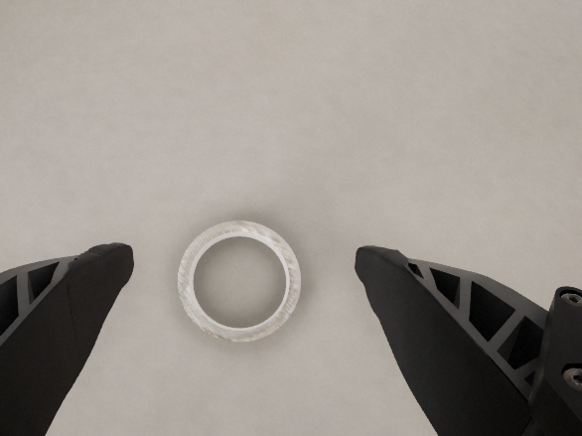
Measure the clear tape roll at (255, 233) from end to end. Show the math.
Actual size ≈ 4.5 cm
Opposite edges: (178, 281), (300, 281)
Apparent size = 300 − 178 = 122 px
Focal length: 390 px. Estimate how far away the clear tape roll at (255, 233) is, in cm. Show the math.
Depth = focal length × actual size ÷ apparent size = 390 × 4.5 ÷ 122 = 14.4 cm
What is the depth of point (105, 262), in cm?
9.6
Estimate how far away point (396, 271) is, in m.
0.088
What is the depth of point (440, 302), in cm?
6.6
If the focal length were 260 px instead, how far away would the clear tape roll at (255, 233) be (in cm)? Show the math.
Depth = focal length × actual size ÷ apparent size = 260 × 4.5 ÷ 122 = 9.6 cm
